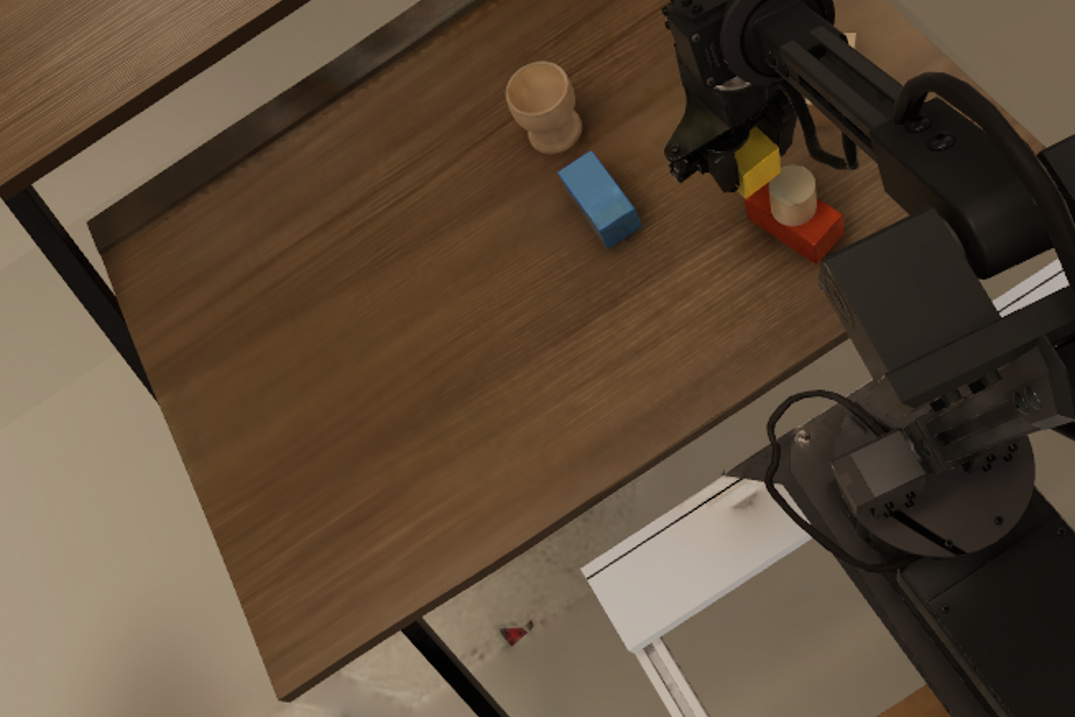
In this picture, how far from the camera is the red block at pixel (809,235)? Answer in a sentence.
From where the picture was taken, the red block at pixel (809,235) is about 695 millimetres away.
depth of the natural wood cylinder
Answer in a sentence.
The z-distance from the camera to the natural wood cylinder is 677 millimetres.
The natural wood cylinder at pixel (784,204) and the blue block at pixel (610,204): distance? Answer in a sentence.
Going straight from the natural wood cylinder at pixel (784,204) to the blue block at pixel (610,204) covers 127 millimetres.
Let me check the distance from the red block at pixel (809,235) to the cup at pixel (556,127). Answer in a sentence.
In the real scene, the red block at pixel (809,235) and the cup at pixel (556,127) are separated by 203 millimetres, point to point.
